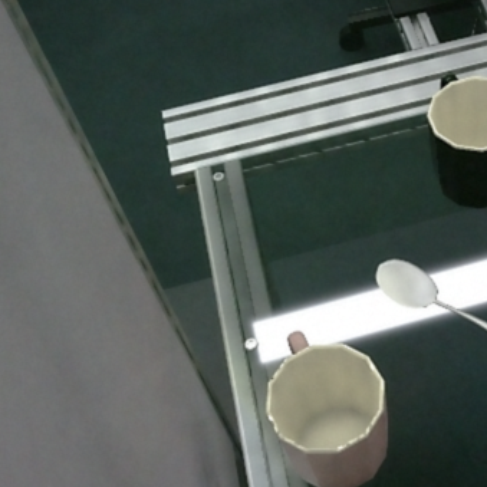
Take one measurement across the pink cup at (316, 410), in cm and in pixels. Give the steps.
Physical size ≈ 8.0 cm
Opposite edges: (265, 410), (386, 410)
Size in the image = 386 − 265 = 121 px
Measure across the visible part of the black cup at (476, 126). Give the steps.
Physical size ≈ 11.1 cm
Opposite edges: (467, 206), (482, 77)
Size in the image = √((482 − 467)² + (206 − 77)²) = 130 px
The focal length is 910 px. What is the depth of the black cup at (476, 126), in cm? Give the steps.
Distance = focal length × physical size ÷ size in the image = 910 × 11.1 ÷ 130 = 77.7 cm
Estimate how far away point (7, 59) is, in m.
0.402
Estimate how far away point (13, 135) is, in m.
0.380
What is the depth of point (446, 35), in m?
2.042
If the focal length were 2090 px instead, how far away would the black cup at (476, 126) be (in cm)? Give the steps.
Distance = focal length × physical size ÷ size in the image = 2090 × 11.1 ÷ 130 = 178.5 cm
